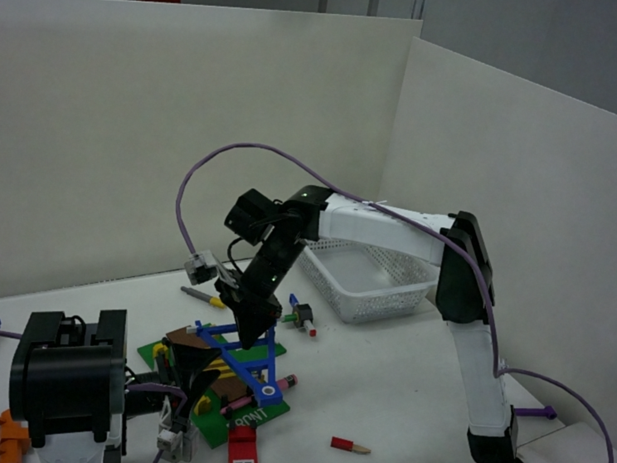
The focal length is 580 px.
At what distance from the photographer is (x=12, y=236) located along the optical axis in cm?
116.5

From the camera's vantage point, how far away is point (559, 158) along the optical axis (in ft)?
3.54

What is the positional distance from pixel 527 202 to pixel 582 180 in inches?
5.14

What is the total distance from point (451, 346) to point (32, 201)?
916 millimetres

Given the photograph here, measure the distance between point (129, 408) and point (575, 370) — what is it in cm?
81.3

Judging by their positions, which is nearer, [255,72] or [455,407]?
[455,407]

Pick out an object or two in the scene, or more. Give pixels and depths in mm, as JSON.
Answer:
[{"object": "grey rod", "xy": [196, 294], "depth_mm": 1281}, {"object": "black hexagonal block", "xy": [301, 309], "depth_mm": 1221}, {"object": "purple bar", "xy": [541, 412], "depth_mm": 1096}, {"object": "trestle", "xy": [271, 391], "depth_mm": 852}]

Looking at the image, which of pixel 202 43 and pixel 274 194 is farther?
pixel 274 194

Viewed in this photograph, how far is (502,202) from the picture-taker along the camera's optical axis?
3.983 ft

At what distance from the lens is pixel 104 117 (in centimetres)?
113.9

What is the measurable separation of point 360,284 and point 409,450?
0.50 metres

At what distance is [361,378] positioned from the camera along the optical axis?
1.13 metres

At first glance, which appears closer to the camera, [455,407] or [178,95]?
[455,407]

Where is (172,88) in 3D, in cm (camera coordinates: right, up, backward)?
(-27.4, 28.9, -117.8)

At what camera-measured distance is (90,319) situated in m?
1.18

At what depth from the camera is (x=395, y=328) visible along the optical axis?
1291 mm

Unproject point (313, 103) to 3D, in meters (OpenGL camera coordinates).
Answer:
(0.013, 0.299, -1.358)

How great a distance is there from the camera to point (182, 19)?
1.12 m
